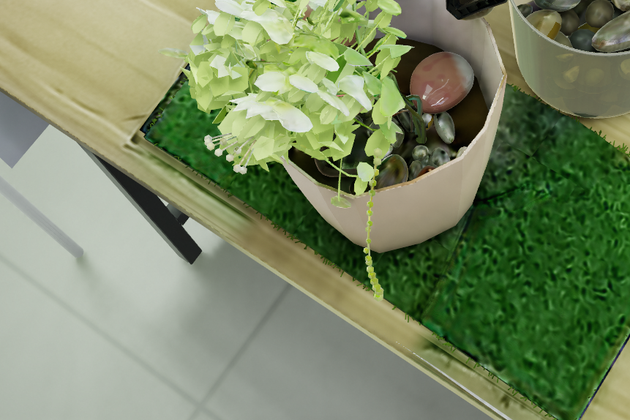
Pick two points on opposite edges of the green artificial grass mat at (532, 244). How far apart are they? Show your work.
Real size: about 24.2 cm
Edges: (462, 353), (605, 134)
Apparent size = sqrt((605 - 462)^2 + (353 - 134)^2) = 262 px
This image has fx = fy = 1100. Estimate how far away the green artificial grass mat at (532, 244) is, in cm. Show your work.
Depth = focal length * real size / apparent size = 1100 * 24.2 / 262 = 101.6 cm
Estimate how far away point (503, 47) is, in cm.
108.2
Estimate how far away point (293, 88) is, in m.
0.722
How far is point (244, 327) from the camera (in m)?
1.771
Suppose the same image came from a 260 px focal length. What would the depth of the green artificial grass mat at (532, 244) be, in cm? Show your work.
Depth = focal length * real size / apparent size = 260 * 24.2 / 262 = 24.0 cm
